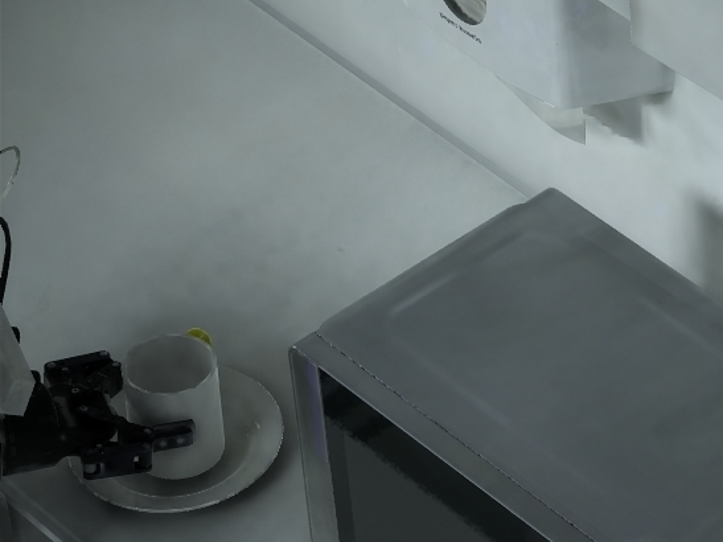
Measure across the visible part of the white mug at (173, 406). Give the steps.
Actual span ~ 12.6 cm
Opposite edges: (165, 333), (182, 478)
Span in the image = sqrt((182 - 165)**2 + (478 - 333)**2) = 146 px
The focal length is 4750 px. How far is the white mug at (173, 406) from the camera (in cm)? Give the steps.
Depth = focal length * actual span / span in the image = 4750 * 12.6 / 146 = 409.9 cm
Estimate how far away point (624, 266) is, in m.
3.926
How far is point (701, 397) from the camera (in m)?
3.796
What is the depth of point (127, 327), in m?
4.274
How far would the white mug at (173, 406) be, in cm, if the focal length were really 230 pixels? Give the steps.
Depth = focal length * actual span / span in the image = 230 * 12.6 / 146 = 19.8 cm
